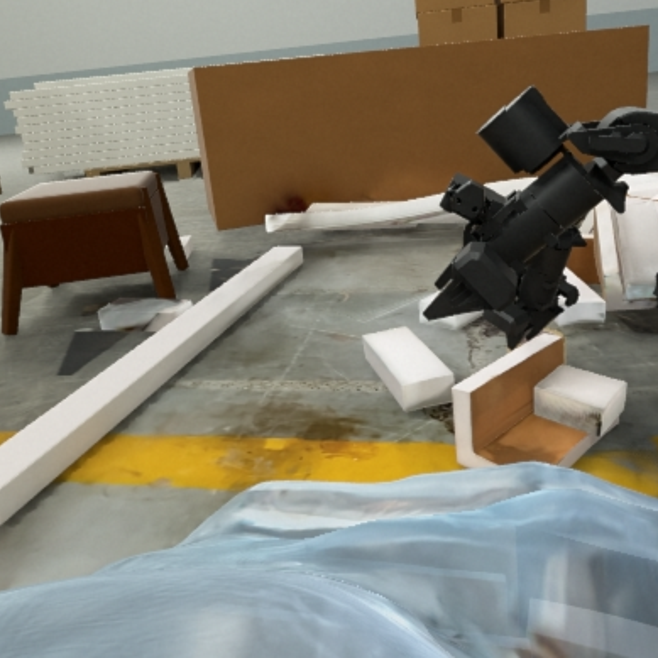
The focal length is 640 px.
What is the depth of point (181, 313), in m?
1.45
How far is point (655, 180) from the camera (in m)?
1.96
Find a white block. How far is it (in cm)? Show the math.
Pixel: (389, 361)
Edge pixels: (385, 385), (431, 351)
Span in pixels = sqrt((431 - 385)**2 + (385 - 351)**2) = 57 px
Physical span ~ 9.8 cm
Depth = focal length * physical span / span in pixels = 640 * 9.8 / 57 = 110.0 cm
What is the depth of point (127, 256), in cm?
153.2
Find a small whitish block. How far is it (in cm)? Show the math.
Pixel: (582, 411)
Edge pixels: (534, 387), (622, 412)
Span in pixels = sqrt((622 - 534)**2 + (412 - 387)**2) = 91 px
Physical span ~ 12.1 cm
Depth = focal length * physical span / span in pixels = 640 * 12.1 / 91 = 85.1 cm
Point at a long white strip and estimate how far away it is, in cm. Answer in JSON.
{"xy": [124, 389], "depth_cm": 106.8}
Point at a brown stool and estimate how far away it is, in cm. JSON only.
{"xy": [44, 251], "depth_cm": 150.0}
